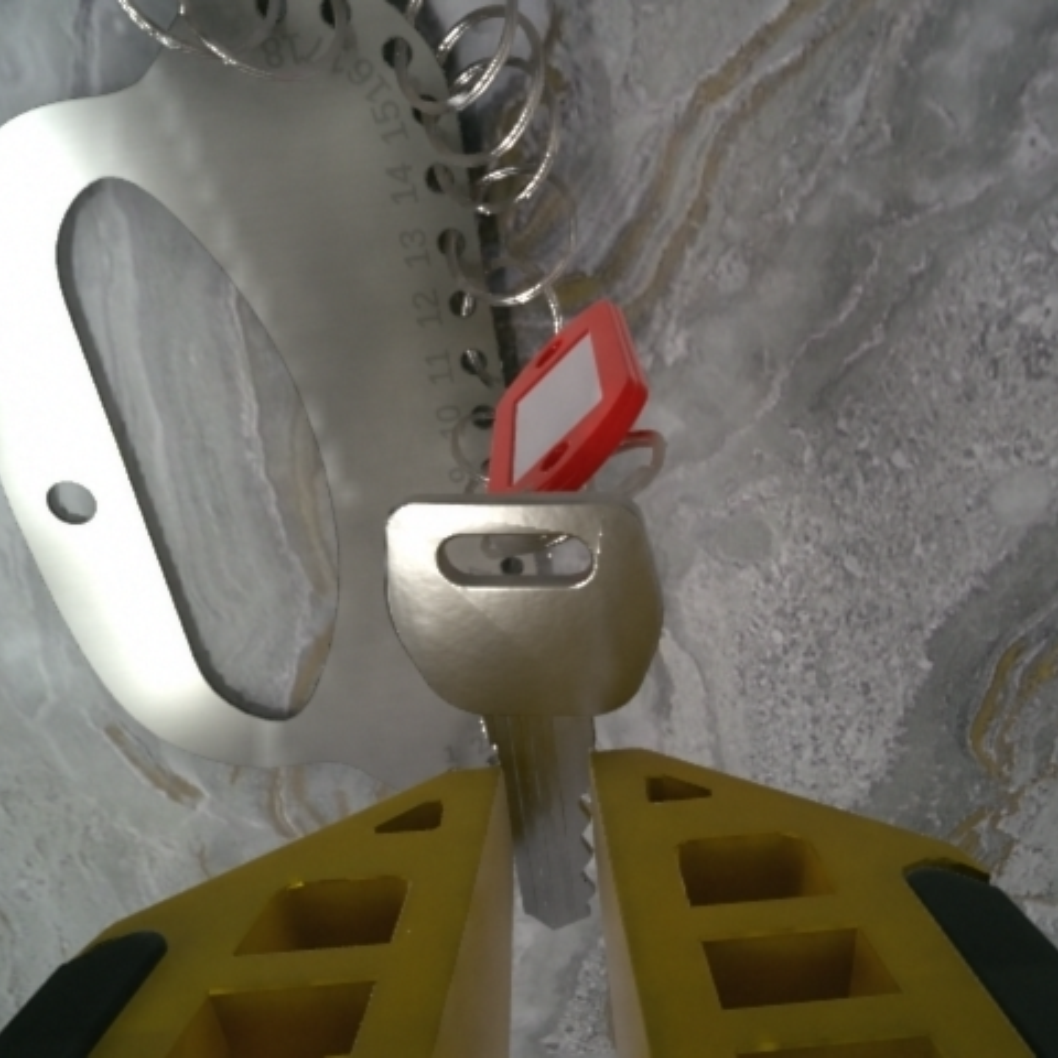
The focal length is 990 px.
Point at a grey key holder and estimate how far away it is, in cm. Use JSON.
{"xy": [362, 292], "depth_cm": 15.6}
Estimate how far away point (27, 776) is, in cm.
19.2
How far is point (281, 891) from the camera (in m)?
0.072
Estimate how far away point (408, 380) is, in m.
0.162
